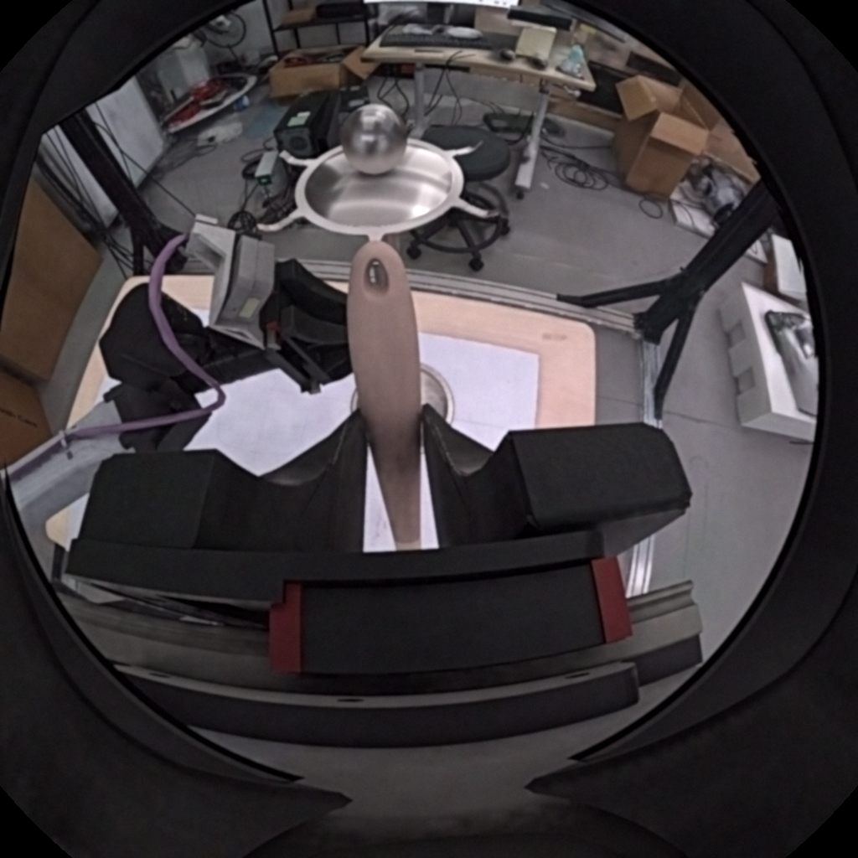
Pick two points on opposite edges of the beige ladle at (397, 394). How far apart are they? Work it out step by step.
Physical size ≈ 2.2 cm
Endpoints: (357, 398), (421, 392)
Size in the image = sqrt((421 - 357)^2 + (398 - 392)^2) = 64 px
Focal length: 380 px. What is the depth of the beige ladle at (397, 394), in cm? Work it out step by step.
Depth = focal length * physical size / size in the image = 380 * 2.2 / 64 = 13.1 cm
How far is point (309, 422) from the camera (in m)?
0.539
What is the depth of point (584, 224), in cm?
147.2
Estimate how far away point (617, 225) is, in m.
1.483
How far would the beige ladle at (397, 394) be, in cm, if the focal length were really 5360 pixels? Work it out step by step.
Depth = focal length * physical size / size in the image = 5360 * 2.2 / 64 = 184.3 cm
